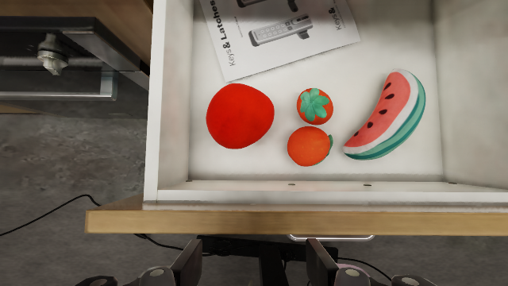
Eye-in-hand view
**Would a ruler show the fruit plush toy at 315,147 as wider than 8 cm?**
nope

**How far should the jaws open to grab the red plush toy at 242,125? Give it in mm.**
roughly 73 mm

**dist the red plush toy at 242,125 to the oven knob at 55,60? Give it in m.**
roughly 0.356 m

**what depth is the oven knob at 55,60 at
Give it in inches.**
roughly 13.3 in

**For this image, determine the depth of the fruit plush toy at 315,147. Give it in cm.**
roughly 25.2 cm

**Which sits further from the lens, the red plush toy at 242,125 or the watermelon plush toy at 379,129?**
the watermelon plush toy

